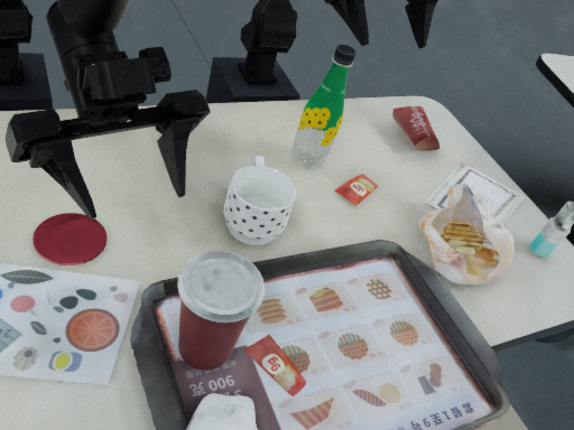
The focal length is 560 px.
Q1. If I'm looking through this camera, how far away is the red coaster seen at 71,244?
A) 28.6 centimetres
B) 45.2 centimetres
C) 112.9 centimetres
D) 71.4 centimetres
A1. D) 71.4 centimetres

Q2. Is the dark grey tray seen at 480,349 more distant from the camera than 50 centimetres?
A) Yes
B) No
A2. A) Yes

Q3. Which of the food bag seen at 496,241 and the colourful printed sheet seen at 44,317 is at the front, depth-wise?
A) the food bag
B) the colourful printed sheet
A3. B) the colourful printed sheet

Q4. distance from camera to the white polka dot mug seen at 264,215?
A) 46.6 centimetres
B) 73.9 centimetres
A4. B) 73.9 centimetres

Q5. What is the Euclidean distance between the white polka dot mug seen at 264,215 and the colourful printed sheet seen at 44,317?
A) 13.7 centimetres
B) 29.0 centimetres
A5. B) 29.0 centimetres

